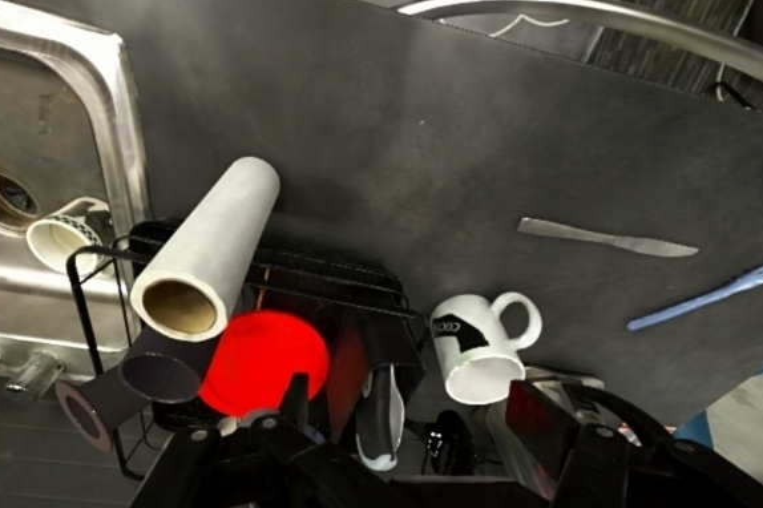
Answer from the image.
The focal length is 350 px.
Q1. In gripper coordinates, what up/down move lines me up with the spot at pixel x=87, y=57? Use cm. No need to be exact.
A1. 20 cm up

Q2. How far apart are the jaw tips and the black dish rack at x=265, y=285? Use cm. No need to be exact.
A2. 16 cm

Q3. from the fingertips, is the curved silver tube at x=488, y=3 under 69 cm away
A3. yes

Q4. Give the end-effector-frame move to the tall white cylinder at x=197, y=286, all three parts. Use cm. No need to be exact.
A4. 11 cm left, then 4 cm up, then 3 cm forward

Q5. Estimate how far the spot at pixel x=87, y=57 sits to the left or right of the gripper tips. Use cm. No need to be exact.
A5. 24 cm left

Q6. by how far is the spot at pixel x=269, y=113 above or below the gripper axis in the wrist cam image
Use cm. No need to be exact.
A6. 17 cm up

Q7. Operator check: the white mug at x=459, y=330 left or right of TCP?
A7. right

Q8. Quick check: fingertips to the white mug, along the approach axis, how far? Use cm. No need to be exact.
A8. 24 cm

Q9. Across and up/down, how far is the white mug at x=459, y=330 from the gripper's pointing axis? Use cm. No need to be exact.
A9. 11 cm right, then 5 cm down

